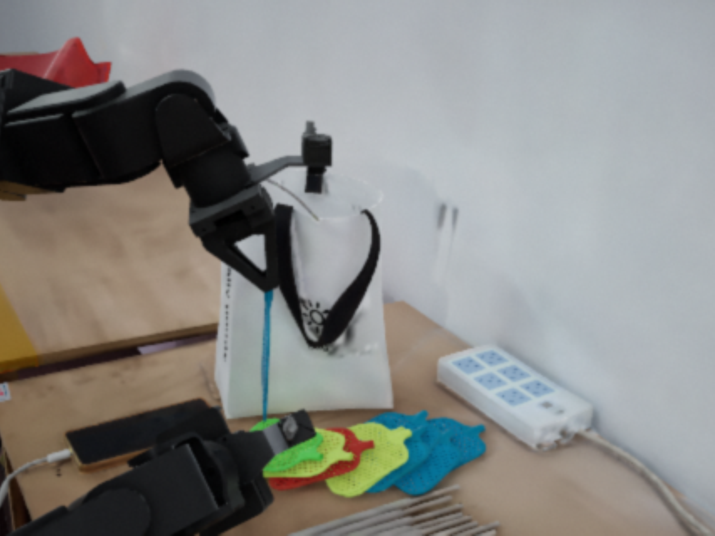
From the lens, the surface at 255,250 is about 1.028m away.
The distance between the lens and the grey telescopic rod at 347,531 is 0.908m.
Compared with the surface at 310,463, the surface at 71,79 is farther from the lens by 1.037m.
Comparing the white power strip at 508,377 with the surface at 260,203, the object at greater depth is the white power strip at 508,377.
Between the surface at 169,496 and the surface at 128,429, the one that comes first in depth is the surface at 169,496.
